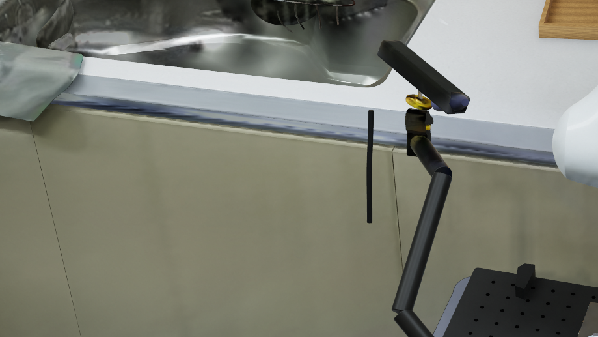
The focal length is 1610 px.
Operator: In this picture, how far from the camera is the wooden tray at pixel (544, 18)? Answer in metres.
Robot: Close to 2.8 metres.
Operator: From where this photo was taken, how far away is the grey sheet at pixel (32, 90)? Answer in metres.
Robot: Its depth is about 2.9 metres.
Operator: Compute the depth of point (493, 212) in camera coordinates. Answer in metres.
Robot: Point (493, 212) sits about 2.7 metres away.
